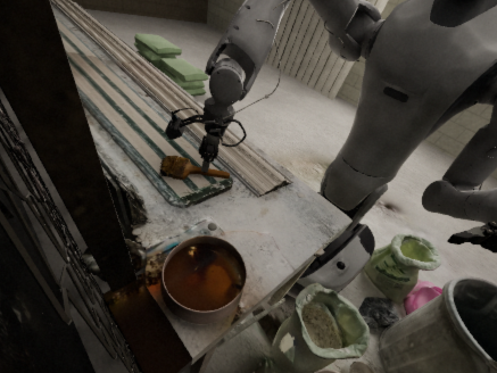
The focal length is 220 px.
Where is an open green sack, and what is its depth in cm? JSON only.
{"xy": [384, 262], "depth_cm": 148.6}
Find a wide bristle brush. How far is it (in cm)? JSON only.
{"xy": [176, 163], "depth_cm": 71.3}
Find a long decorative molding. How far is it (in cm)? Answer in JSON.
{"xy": [164, 98], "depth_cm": 102.4}
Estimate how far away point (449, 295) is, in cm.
98.2
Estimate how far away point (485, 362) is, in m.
0.839
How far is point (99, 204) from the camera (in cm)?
30.7
